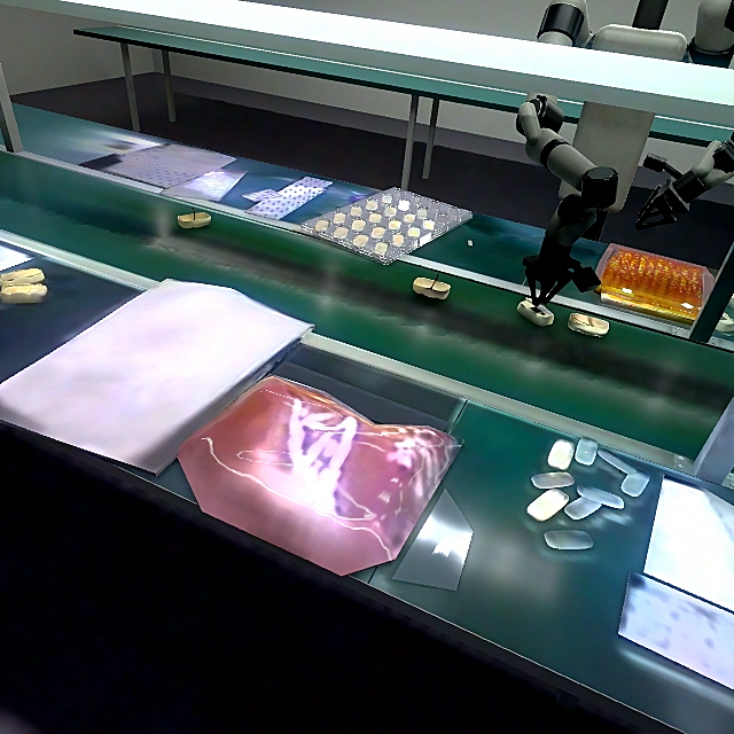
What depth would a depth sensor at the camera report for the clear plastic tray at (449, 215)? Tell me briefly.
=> 160.6 centimetres, roughly.
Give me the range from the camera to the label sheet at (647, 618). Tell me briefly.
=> Around 65.9 centimetres.
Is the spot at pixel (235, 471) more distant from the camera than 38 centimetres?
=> Yep
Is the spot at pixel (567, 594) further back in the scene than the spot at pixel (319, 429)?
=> Nope
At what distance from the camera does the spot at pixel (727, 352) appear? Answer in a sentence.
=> The spot at pixel (727, 352) sits about 117.0 centimetres away.
